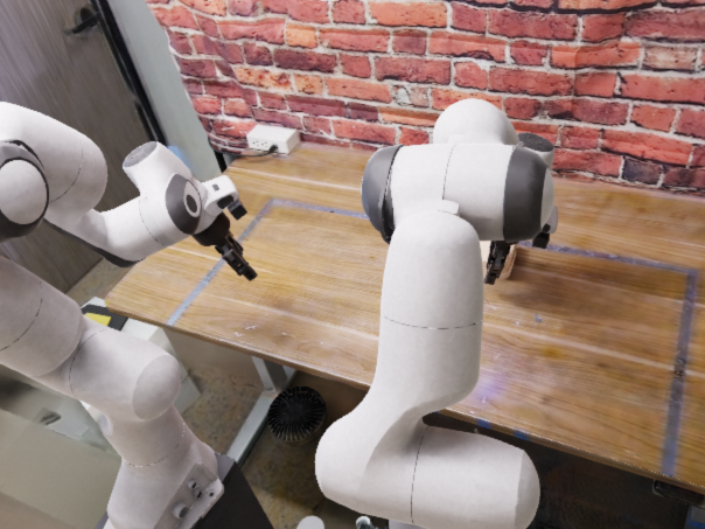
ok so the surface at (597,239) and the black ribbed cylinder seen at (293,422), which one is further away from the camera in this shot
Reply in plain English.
Farther: the black ribbed cylinder seen at (293,422)
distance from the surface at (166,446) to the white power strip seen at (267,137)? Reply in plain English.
roughly 3.6 feet
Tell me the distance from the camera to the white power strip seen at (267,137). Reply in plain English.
Looks like 6.2 feet.
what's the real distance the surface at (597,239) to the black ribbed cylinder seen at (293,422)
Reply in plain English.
About 3.9 feet apart.
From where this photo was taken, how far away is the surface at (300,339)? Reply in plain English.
The camera is 4.5 feet from the surface at (300,339).
